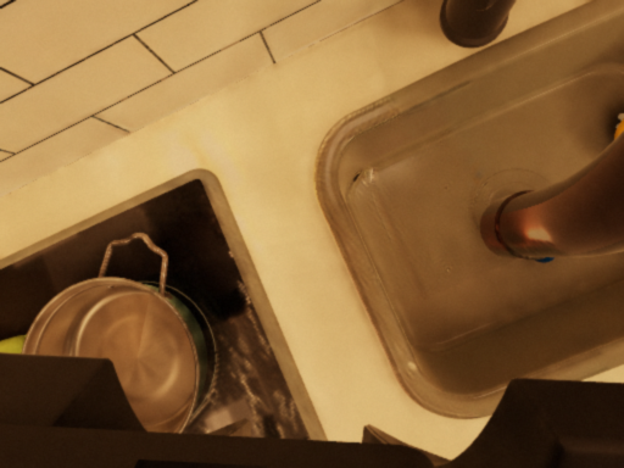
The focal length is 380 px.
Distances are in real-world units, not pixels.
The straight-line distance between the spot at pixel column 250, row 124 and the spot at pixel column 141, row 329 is 0.14 m.
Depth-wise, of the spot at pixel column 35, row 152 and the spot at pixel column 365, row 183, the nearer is the spot at pixel column 35, row 152.
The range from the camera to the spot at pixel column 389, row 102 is 0.21 m.
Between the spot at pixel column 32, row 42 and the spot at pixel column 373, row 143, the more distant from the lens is the spot at pixel column 373, row 143.
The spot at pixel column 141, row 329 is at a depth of 0.22 m.
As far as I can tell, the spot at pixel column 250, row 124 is 0.23 m from the camera.
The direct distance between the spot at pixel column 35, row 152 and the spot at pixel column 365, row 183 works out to 0.21 m.
